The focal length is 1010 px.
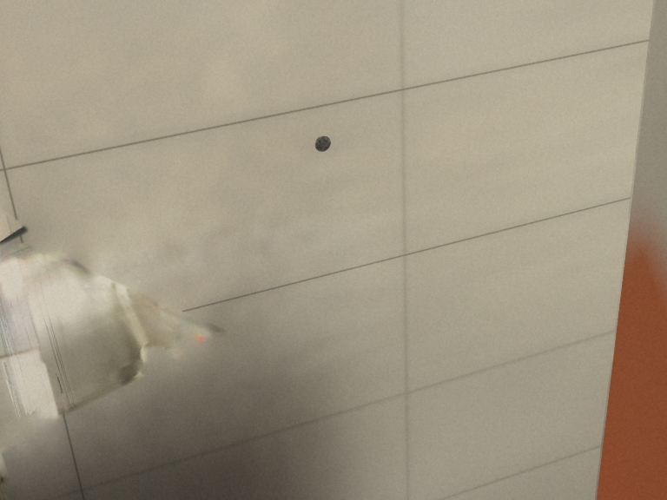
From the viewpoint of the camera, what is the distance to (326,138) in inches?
60.93
